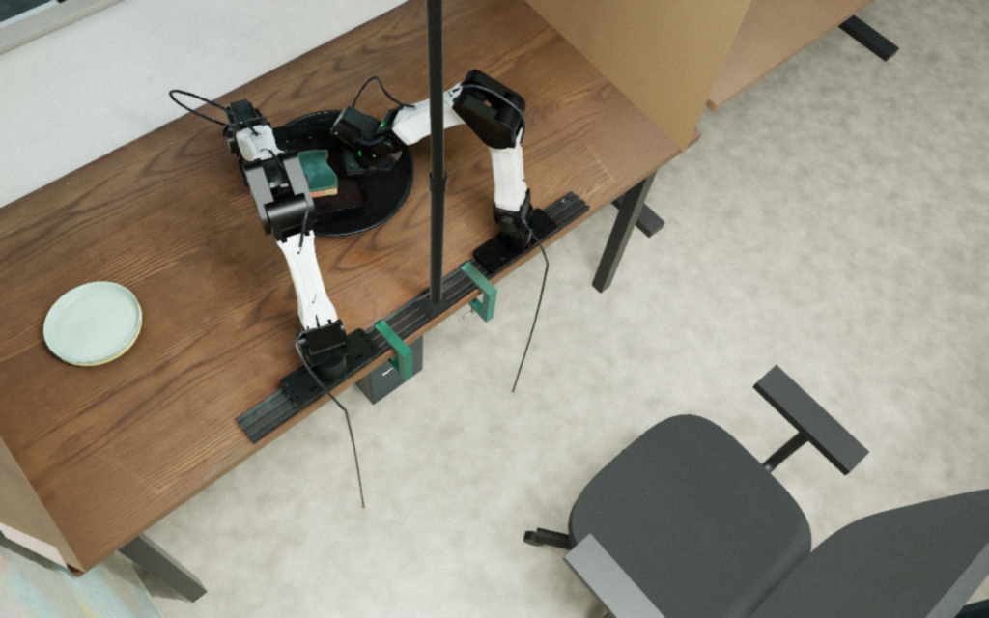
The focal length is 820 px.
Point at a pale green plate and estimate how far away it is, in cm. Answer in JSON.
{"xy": [110, 310], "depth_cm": 166.9}
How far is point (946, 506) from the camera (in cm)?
143.7
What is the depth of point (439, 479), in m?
2.333
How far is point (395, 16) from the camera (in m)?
2.167
